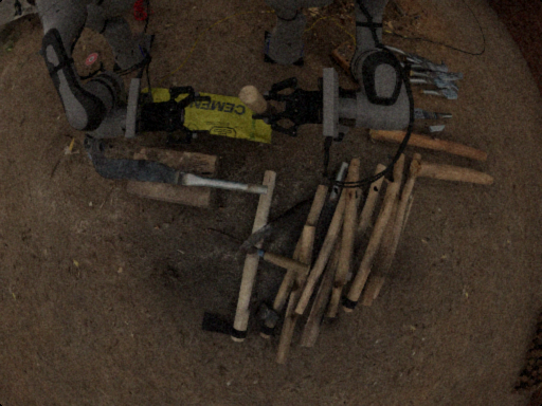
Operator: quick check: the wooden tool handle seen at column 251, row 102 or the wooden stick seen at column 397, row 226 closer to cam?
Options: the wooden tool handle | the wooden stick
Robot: the wooden tool handle
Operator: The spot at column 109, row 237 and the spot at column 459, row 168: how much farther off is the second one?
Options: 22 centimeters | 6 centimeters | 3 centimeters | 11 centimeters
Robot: 11 centimeters
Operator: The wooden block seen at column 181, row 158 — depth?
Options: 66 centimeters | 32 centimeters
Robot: 66 centimeters
